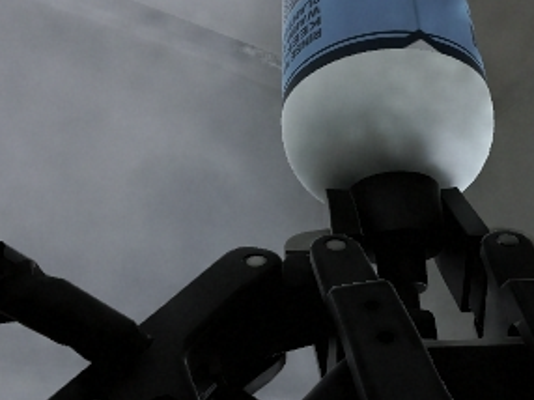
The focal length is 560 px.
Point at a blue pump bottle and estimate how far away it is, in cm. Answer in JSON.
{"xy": [361, 109], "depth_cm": 14.8}
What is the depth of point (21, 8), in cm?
26.5
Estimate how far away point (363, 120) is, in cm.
14.8
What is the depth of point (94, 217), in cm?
23.0
